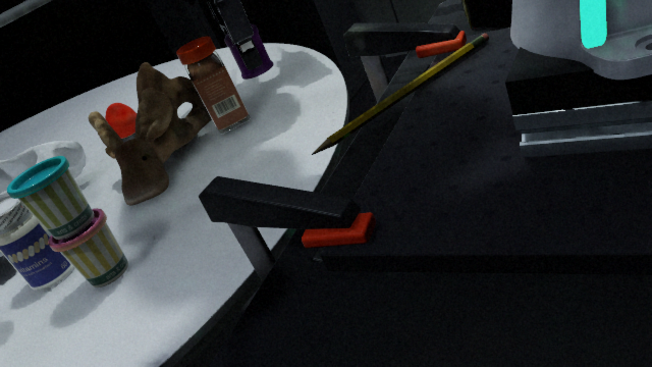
Estimate, in the real 3D scene, the distance from the pink-lidded modeling clay tub located at (109, 258) to the purple plastic container located at (264, 56). (Unit: centimetres) Round it. Use a full sentence.
A string stretched from the pink-lidded modeling clay tub located at (109, 258) to the purple plastic container located at (264, 56) would measure 37 centimetres.
Roughly how long would you say the spice jar located at (227, 104) is (centimetres)? Round it. Use a full sentence.
The longest side of the spice jar located at (227, 104) is approximately 9 centimetres.
What depth would a depth sensor at the camera report for the pink-lidded modeling clay tub located at (109, 258) (centimetres)? Round it. Use a full sentence.
In this image, the depth of the pink-lidded modeling clay tub located at (109, 258) is roughly 51 centimetres.
